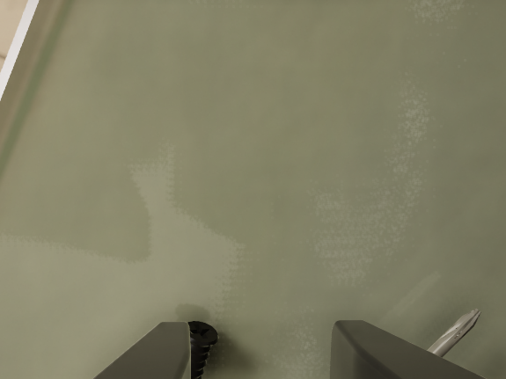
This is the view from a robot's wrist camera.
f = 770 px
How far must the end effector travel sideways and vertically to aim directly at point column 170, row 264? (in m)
0.013 m left / 0.007 m up.
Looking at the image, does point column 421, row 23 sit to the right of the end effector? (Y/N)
Y.
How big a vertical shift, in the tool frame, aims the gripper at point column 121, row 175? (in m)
0.022 m up.
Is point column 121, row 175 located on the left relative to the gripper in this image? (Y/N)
Y.
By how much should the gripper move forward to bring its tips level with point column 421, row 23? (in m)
About 0.023 m.
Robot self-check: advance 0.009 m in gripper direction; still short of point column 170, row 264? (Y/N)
Y.
